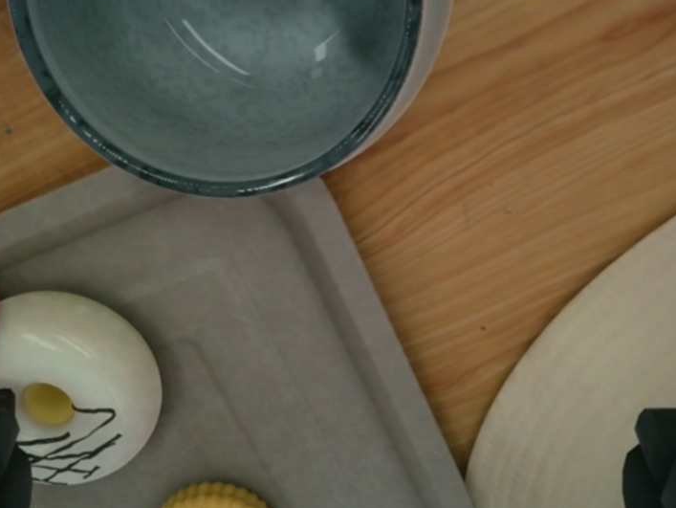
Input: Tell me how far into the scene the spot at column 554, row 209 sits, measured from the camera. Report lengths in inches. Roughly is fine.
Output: Roughly 11 in.
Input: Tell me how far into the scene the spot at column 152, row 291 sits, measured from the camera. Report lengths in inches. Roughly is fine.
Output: Roughly 11 in.
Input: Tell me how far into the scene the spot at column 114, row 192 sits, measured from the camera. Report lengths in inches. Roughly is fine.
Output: Roughly 11 in.
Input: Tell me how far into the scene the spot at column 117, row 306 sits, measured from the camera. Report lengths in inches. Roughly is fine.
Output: Roughly 12 in.
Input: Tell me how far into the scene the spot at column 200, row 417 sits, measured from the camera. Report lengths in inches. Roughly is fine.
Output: Roughly 12 in.
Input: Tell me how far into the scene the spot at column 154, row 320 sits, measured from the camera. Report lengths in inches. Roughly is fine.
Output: Roughly 12 in.
